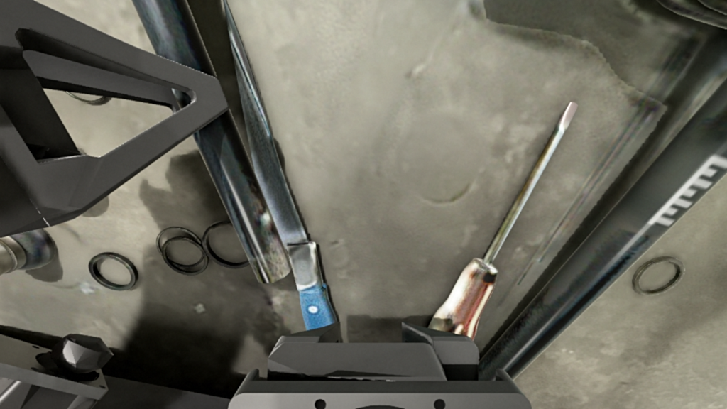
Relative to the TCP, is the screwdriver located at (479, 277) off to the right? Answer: yes
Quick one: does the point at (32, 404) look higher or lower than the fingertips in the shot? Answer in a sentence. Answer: The point at (32, 404) is lower in the shot.
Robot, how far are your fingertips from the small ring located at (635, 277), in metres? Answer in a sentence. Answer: The Euclidean distance from the gripper fingertips to the small ring located at (635, 277) is 0.226 meters.
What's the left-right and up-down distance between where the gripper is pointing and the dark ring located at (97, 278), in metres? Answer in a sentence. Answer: For a straight-on approach to the dark ring located at (97, 278), shift the end effector 0.229 meters left and 0.028 meters up.
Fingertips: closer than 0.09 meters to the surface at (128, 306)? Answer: no
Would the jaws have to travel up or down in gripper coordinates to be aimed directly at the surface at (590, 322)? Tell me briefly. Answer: Move down.
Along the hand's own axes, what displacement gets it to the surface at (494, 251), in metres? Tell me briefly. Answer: Move 0.093 meters right, 0.056 meters up and 0.010 meters forward.
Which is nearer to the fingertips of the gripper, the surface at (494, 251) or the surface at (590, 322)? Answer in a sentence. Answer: The hand is nearer to either the surface at (494, 251) or the surface at (590, 322), and that one is the surface at (494, 251).
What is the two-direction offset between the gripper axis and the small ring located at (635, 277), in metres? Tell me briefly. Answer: Move 0.222 meters right and 0.029 meters up.
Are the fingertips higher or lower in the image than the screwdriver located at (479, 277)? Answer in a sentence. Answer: In the image, the fingertips appear lower than the screwdriver located at (479, 277).
